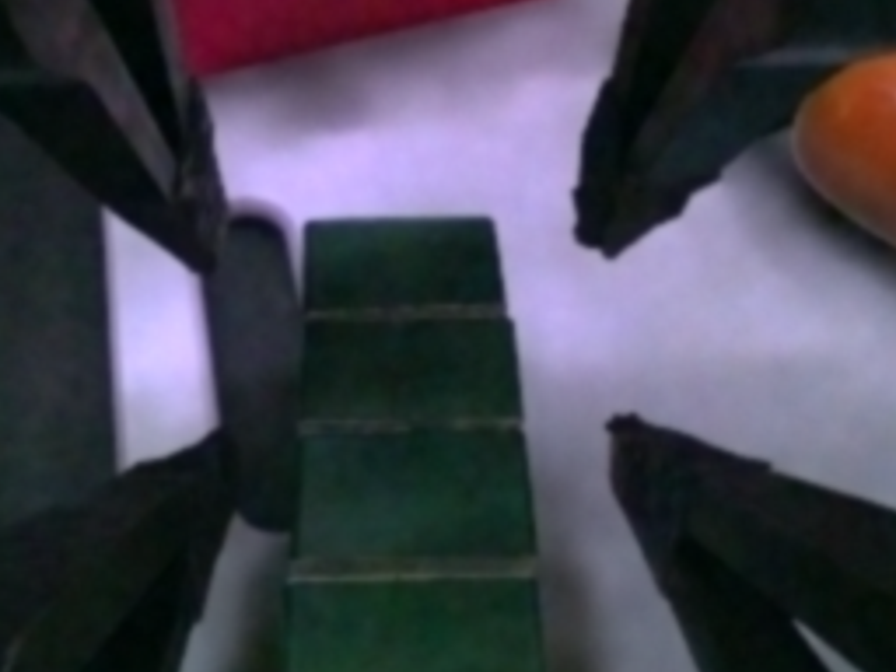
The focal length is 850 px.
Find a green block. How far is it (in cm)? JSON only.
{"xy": [341, 386], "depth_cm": 14.1}
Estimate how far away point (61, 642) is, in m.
0.08
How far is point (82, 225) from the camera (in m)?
0.21
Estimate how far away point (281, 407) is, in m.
0.19
